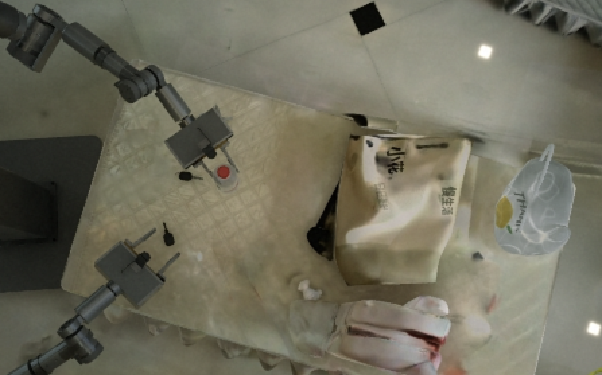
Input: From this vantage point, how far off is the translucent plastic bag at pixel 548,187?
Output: 1.98 m
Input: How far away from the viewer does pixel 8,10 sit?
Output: 1.86 m
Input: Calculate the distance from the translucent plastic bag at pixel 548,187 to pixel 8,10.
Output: 1.39 m
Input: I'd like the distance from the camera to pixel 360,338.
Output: 1.87 m
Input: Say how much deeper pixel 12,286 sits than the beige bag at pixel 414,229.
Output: 0.45 m
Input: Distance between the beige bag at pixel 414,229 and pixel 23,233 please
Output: 1.15 m
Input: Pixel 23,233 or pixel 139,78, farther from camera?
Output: pixel 23,233
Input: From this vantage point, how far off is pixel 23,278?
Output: 2.48 m
